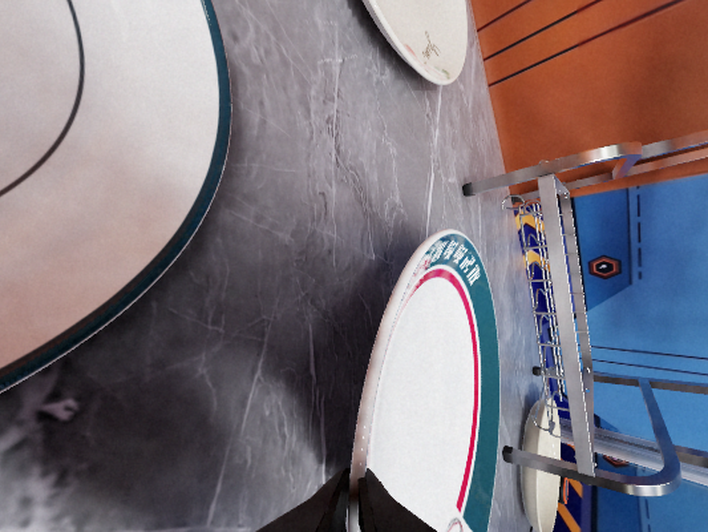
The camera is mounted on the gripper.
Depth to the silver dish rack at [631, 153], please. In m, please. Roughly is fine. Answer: Somewhere near 0.23 meters.
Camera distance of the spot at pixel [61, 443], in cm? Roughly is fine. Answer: 9 centimeters.
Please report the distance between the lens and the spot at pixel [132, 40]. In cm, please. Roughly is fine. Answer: That's 10 centimeters.
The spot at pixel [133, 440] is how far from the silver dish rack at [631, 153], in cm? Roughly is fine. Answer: The distance is about 37 centimeters.
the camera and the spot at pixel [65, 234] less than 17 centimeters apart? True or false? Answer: True.
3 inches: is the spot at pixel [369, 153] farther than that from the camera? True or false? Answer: True.
